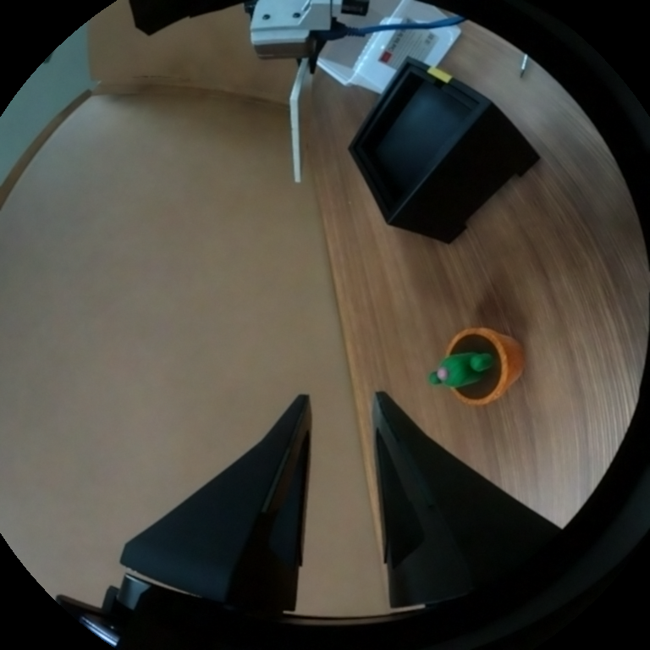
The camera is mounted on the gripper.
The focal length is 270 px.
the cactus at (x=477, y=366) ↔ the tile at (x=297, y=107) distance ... 9.2 inches
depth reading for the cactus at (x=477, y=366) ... 5.8 inches
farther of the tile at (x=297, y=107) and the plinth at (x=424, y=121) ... The plinth
